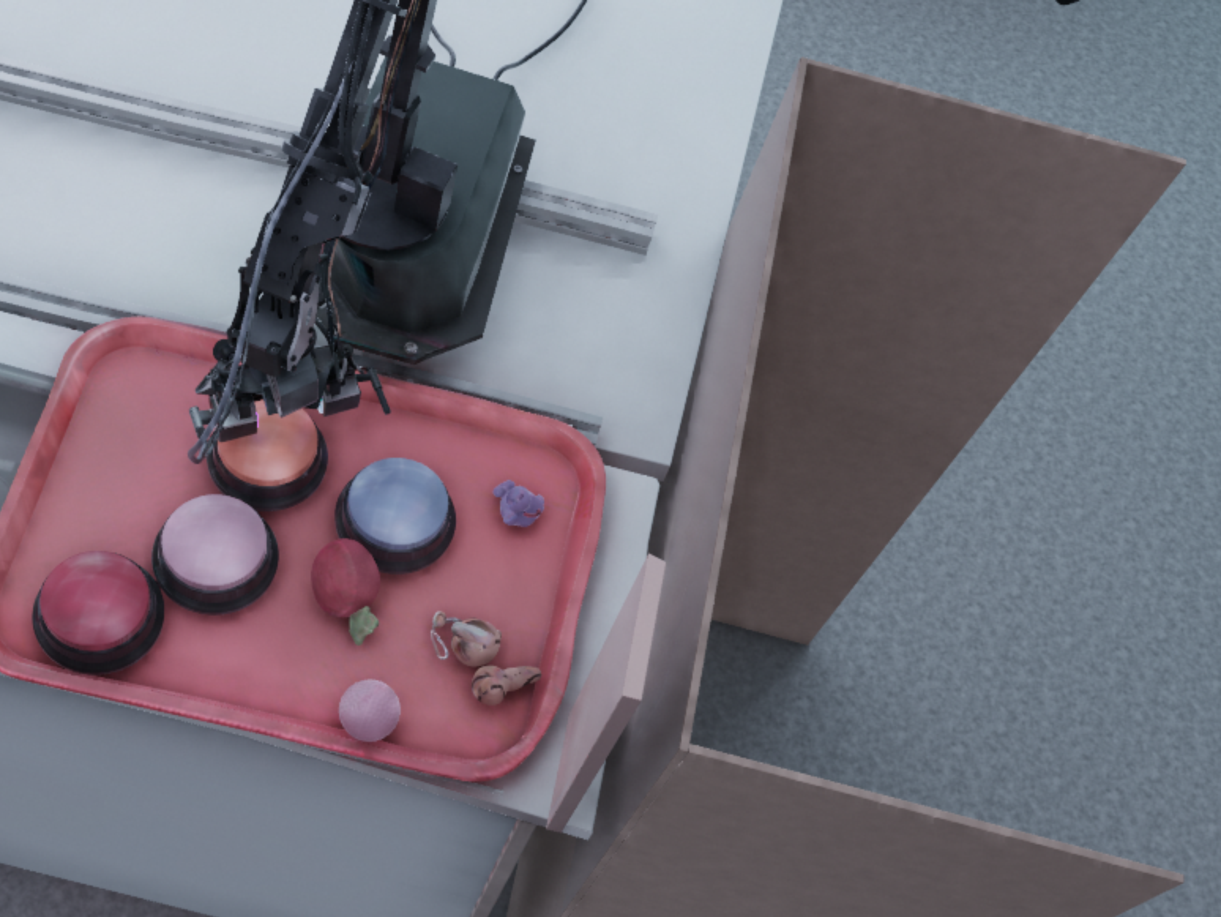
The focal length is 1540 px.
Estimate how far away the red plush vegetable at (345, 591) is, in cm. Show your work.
Real span ~ 4.9 cm
Edge pixels: (325, 612), (375, 563)
Apparent span = sqrt((375 - 325)**2 + (612 - 563)**2) = 70 px
Depth = focal length * real span / apparent span = 1540 * 4.9 / 70 = 107.8 cm
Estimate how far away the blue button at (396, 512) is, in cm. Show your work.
Real span ~ 8.7 cm
Edge pixels: (353, 476), (444, 553)
Apparent span = sqrt((444 - 353)**2 + (553 - 476)**2) = 119 px
Depth = focal length * real span / apparent span = 1540 * 8.7 / 119 = 112.6 cm
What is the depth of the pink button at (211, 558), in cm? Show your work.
Real span ~ 8.6 cm
Edge pixels: (171, 599), (258, 512)
Apparent span = sqrt((258 - 171)**2 + (599 - 512)**2) = 123 px
Depth = focal length * real span / apparent span = 1540 * 8.6 / 123 = 107.7 cm
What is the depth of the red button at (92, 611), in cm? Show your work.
Real span ~ 8.6 cm
Edge pixels: (41, 585), (155, 643)
Apparent span = sqrt((155 - 41)**2 + (643 - 585)**2) = 128 px
Depth = focal length * real span / apparent span = 1540 * 8.6 / 128 = 103.5 cm
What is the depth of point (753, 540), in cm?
176.8
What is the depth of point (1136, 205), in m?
1.203
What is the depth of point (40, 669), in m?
1.042
